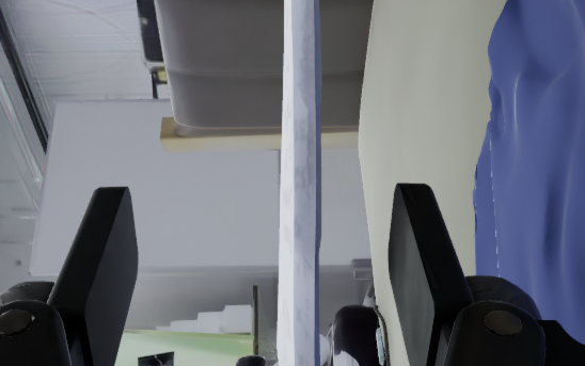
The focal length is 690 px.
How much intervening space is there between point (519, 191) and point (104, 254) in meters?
0.363

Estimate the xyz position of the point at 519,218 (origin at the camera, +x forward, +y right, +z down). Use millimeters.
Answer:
(437, 141, 22)

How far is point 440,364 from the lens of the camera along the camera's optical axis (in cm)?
10.7

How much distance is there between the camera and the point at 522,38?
1.497 ft

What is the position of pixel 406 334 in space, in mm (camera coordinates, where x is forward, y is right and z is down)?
(126, 21, 27)

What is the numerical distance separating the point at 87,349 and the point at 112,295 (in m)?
0.016

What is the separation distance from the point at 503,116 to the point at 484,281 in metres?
0.397

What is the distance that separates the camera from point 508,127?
18.55 inches

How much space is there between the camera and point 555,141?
0.387 meters

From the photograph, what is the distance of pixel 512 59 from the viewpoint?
18.26 inches

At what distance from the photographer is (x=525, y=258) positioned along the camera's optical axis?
1.416 feet

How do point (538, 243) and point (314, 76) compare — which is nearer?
point (314, 76)

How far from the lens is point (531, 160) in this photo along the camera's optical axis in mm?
417

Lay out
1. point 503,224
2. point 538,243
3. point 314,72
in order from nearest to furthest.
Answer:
point 314,72 < point 538,243 < point 503,224

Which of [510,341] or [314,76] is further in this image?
[314,76]

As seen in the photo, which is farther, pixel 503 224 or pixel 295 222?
pixel 503 224

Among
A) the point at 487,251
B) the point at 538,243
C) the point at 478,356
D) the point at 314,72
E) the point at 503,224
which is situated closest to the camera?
the point at 478,356

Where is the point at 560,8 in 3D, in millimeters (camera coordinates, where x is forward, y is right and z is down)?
(398, 152, -99)

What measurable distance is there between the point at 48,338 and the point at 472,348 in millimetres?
57

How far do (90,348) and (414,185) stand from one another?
66 mm

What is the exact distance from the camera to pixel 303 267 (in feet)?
0.455

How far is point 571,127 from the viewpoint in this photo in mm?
373

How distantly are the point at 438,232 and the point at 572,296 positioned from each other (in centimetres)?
28.6
